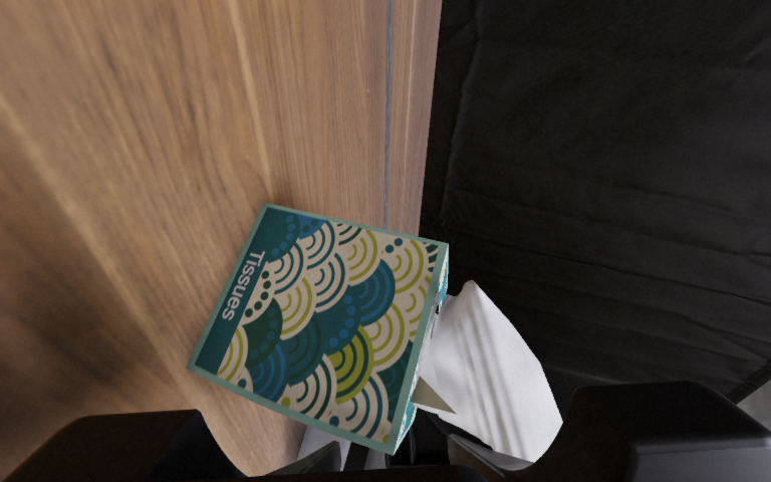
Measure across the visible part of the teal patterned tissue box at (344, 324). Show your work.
Physical size ≈ 11.5 cm
Edges: (308, 425), (380, 228)
Size in the image = √((380 - 308)² + (425 - 228)²) = 210 px
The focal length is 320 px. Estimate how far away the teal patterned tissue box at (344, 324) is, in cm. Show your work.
Depth = focal length · physical size / size in the image = 320 · 11.5 / 210 = 17.5 cm
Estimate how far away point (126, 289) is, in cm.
14.5
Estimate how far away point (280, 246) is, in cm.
20.6
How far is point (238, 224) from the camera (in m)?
0.203
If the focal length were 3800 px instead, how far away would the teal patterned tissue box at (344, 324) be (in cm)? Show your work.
Depth = focal length · physical size / size in the image = 3800 · 11.5 / 210 = 208.1 cm
